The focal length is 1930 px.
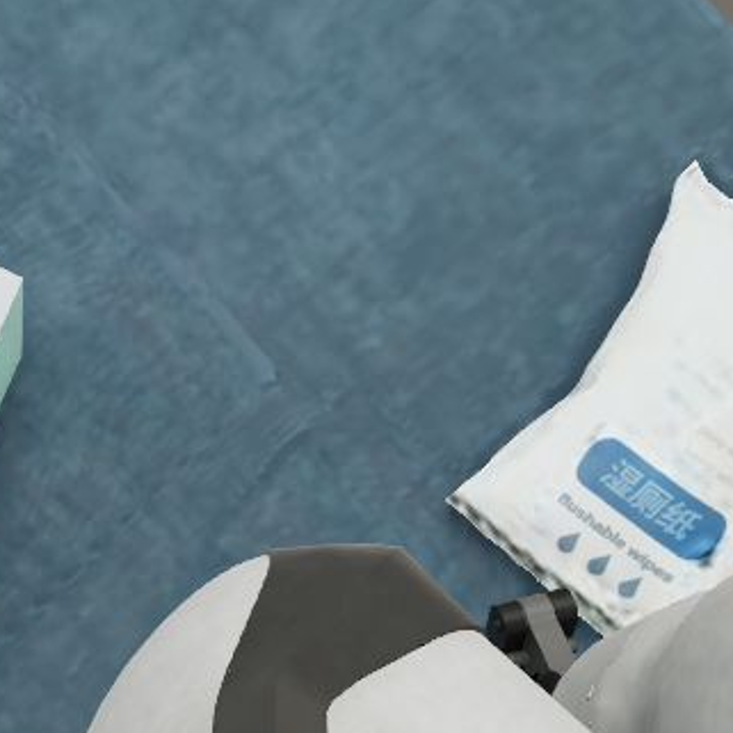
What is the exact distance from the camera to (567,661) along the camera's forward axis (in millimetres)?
599

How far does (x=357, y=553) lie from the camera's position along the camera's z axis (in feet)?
1.29

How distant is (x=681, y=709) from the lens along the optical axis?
0.42 meters

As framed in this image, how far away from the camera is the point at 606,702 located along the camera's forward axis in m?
0.47

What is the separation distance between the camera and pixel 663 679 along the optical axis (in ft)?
1.42

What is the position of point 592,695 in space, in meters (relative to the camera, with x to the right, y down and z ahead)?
(0.054, 0.079, 0.483)

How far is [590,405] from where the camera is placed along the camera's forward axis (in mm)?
795

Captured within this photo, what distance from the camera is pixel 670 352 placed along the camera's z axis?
80.6cm

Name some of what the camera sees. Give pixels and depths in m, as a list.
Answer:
- white tissue pack (672,485): 0.790 m

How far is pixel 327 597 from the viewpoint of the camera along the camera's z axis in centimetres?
37.3

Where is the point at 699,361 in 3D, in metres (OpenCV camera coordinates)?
(0.136, -0.003, 0.807)
